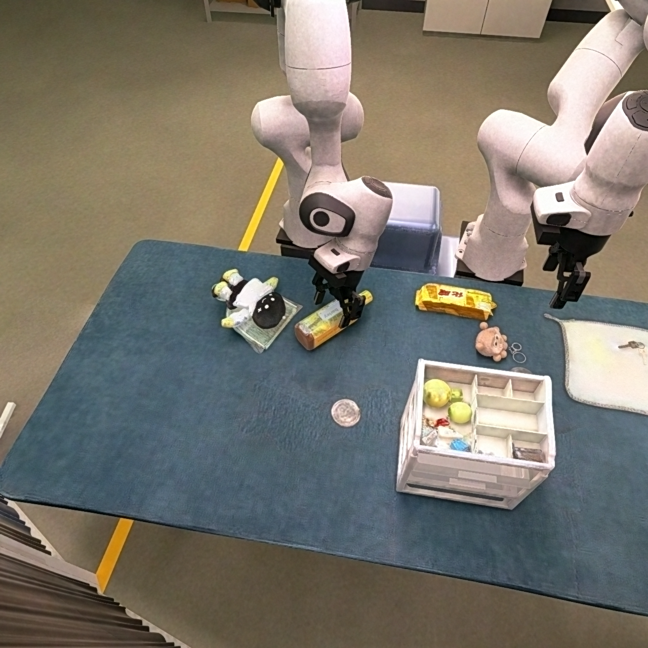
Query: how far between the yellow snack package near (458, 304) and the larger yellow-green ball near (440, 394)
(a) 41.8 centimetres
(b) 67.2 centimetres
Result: a
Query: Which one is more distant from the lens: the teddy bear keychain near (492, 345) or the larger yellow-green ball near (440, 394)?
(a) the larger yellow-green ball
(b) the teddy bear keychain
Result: b
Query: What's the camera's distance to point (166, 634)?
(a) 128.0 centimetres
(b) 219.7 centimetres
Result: a
